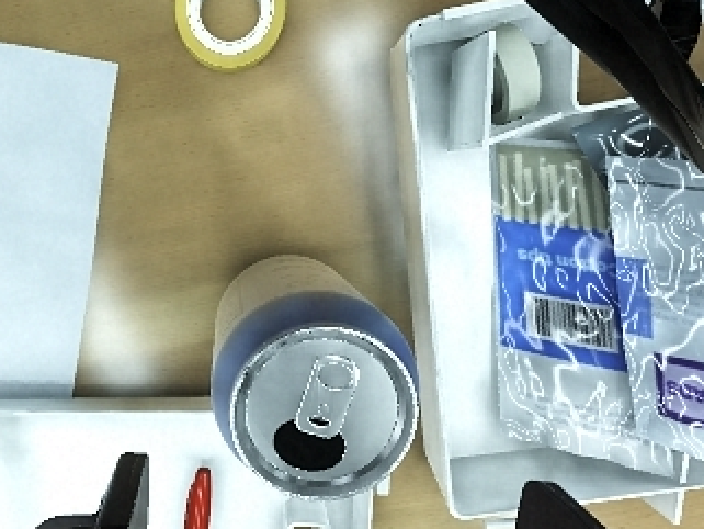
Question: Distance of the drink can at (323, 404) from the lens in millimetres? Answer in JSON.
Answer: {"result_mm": 178}

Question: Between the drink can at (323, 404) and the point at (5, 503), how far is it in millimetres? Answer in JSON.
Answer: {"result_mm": 210}

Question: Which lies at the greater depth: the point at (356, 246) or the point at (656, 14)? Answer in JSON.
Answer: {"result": "point at (356, 246)"}

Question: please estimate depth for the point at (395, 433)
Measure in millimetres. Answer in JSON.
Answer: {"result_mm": 186}

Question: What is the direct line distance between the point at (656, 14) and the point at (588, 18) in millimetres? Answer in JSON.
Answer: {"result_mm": 6}

